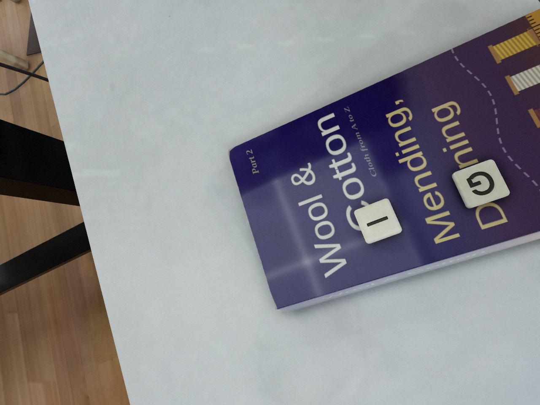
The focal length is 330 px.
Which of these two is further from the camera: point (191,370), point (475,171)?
Point (191,370).

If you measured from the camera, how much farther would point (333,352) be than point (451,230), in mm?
37 mm.

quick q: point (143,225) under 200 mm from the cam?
No.

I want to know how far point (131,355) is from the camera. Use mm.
251 mm.

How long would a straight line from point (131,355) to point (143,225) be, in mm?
98 mm.

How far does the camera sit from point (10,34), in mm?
1344 mm.

